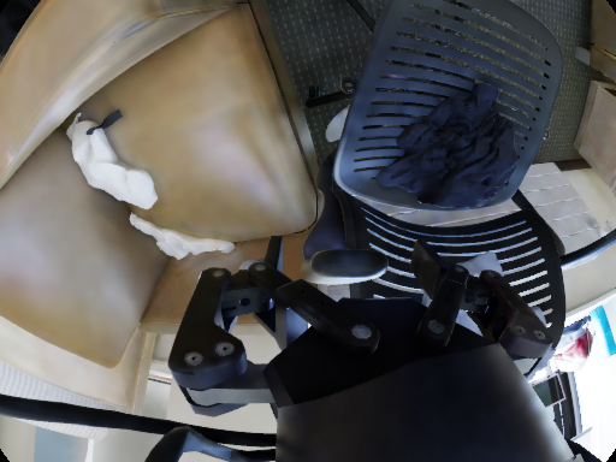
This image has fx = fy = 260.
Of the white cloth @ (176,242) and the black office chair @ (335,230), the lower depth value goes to the black office chair.
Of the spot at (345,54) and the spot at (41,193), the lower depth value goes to the spot at (41,193).
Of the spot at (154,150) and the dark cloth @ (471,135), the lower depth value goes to the dark cloth @ (471,135).
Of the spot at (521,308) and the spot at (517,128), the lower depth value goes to the spot at (521,308).
